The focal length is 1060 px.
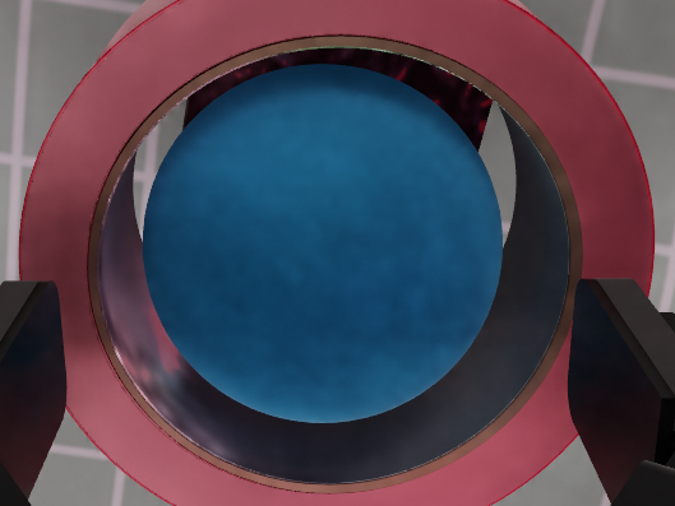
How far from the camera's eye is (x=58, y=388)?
0.495 ft

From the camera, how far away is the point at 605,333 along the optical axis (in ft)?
0.452

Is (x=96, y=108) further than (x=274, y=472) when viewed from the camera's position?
No

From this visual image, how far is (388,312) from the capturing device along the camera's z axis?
0.509ft

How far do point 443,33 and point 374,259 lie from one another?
0.113ft

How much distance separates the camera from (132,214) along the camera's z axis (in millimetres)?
204

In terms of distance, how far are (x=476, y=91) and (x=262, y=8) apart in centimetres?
6.3

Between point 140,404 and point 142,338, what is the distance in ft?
0.053

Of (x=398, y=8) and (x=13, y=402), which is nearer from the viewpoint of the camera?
(x=13, y=402)

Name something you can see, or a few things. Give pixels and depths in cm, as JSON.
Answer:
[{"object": "blue ball", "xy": [320, 314], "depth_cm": 15.3}]

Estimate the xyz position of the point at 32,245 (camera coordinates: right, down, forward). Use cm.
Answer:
(-4.8, -0.1, 16.4)

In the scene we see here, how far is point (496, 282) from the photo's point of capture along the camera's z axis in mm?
174

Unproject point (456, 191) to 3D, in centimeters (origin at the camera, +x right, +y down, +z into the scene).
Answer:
(1.8, -0.9, 16.1)

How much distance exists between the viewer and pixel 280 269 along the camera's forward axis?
152 millimetres

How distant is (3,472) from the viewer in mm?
90

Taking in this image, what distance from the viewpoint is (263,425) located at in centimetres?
19.6

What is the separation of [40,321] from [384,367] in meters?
0.052
